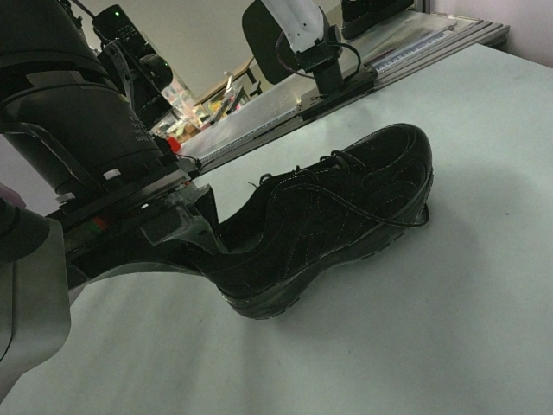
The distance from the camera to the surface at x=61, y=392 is 13.7 inches.
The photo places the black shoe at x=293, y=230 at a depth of 6.4 inches.
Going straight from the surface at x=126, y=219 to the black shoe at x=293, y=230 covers 4.5 inches.
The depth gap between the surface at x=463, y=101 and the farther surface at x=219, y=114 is 33.2 inches.
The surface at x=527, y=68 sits 10.5 inches from the camera.
